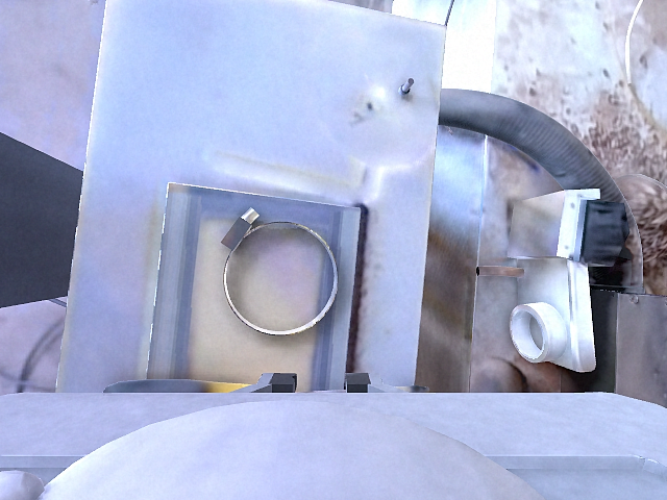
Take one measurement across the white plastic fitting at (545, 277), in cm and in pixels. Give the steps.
True size: about 21.5 cm
Opposite edges: (525, 359), (568, 189)
Apparent size = sqrt((568 - 525)^2 + (359 - 189)^2) = 175 px
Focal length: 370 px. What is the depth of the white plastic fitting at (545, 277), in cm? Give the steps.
Distance from the camera = focal length * true size / apparent size = 370 * 21.5 / 175 = 45.5 cm
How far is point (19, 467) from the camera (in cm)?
7.9
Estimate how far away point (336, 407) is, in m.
0.041
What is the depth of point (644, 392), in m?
0.453
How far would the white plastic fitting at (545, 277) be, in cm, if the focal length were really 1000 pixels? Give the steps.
Distance from the camera = focal length * true size / apparent size = 1000 * 21.5 / 175 = 122.9 cm
